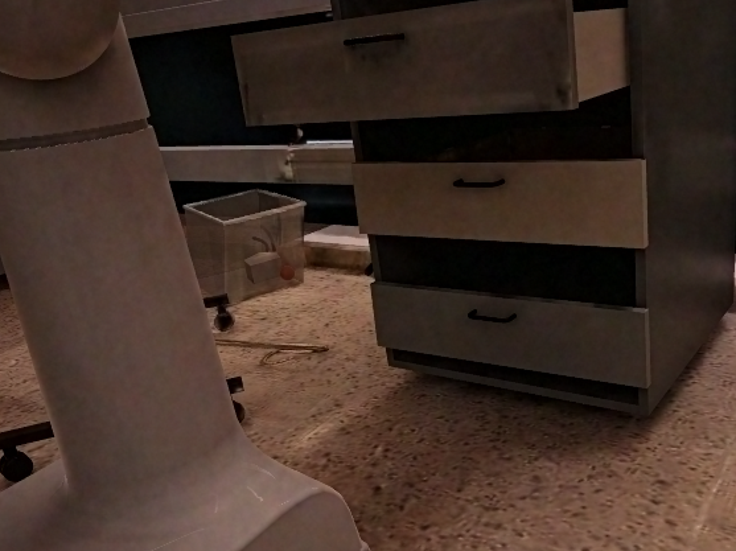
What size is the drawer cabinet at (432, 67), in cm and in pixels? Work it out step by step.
Physical span ≈ 61.7 cm
Opposite edges: (240, 95), (628, 40)
Span in the image = sqrt((628 - 240)^2 + (95 - 40)^2) = 392 px
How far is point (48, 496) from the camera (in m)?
0.81
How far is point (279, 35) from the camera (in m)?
1.11
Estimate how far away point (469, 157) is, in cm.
169.0
